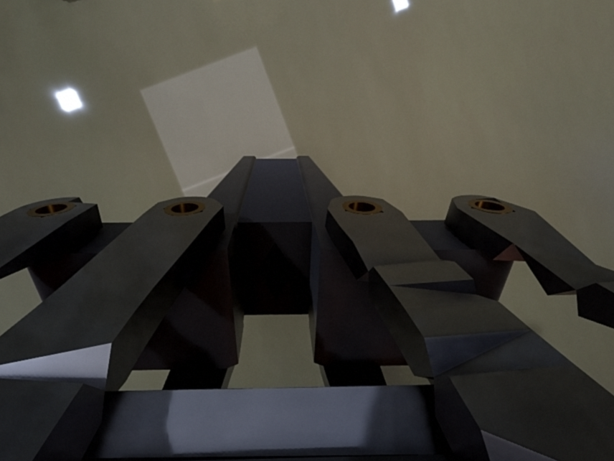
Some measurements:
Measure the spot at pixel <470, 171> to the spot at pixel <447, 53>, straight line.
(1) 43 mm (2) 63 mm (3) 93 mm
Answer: 2
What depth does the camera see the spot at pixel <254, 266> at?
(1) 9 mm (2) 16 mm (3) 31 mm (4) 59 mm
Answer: 4
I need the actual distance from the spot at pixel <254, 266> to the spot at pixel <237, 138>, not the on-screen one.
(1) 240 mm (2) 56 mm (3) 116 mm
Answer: 3
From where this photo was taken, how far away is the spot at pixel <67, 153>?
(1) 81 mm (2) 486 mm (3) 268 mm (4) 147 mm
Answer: 4
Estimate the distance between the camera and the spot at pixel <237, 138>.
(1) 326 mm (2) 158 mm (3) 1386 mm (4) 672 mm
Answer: 2
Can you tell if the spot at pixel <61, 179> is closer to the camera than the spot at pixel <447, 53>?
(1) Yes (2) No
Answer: 1
